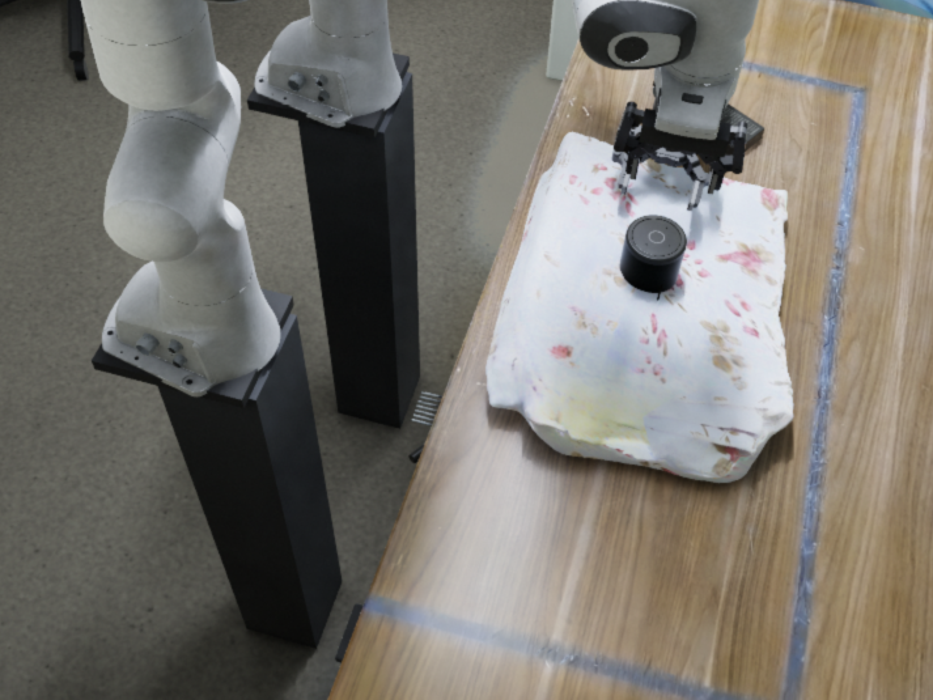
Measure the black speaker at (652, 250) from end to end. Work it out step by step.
Real span ≈ 10.0 cm
Endpoints: (642, 290), (662, 216)
Span in pixels = √((662 − 642)² + (290 − 216)²) = 77 px
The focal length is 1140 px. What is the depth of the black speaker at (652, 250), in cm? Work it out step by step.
Depth = focal length × real span ÷ span in pixels = 1140 × 10.0 ÷ 77 = 148.1 cm
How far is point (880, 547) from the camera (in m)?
1.357
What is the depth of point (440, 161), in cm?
290.2
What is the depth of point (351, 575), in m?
2.231
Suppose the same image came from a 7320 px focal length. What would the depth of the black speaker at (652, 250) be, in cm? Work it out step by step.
Depth = focal length × real span ÷ span in pixels = 7320 × 10.0 ÷ 77 = 950.6 cm
